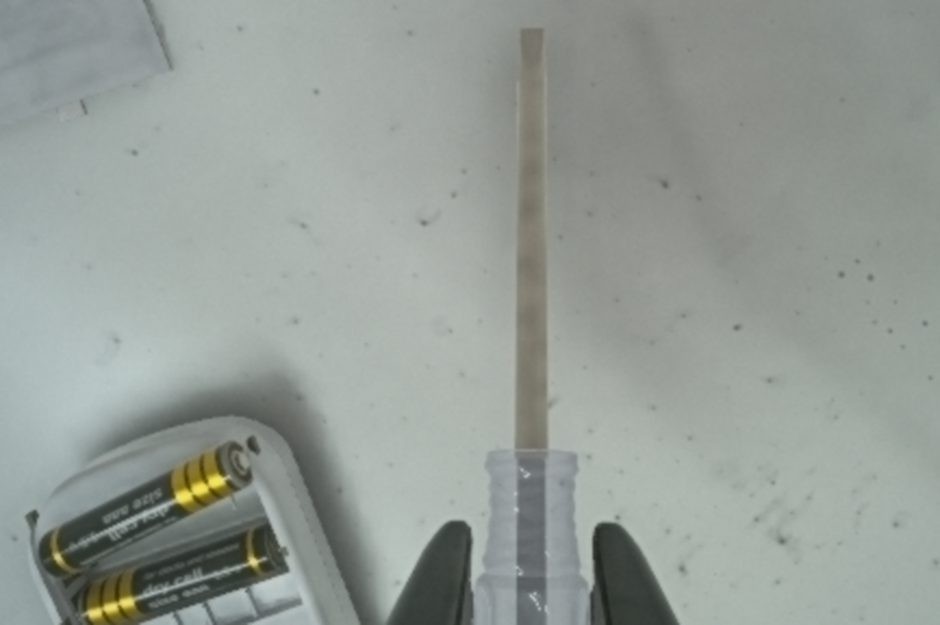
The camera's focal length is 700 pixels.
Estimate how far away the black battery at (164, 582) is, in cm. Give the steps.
Physical span ≈ 4.3 cm
Opposite edges: (78, 612), (275, 544)
Span in pixels = √((275 − 78)² + (612 − 544)²) = 208 px
Depth = focal length × physical span ÷ span in pixels = 700 × 4.3 ÷ 208 = 14.5 cm
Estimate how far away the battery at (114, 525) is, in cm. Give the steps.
Physical span ≈ 4.4 cm
Opposite edges: (41, 562), (247, 459)
Span in pixels = √((247 − 41)² + (562 − 459)²) = 230 px
Depth = focal length × physical span ÷ span in pixels = 700 × 4.4 ÷ 230 = 13.4 cm
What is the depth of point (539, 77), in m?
0.12
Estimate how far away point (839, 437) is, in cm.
17.0
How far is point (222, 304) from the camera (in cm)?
15.8
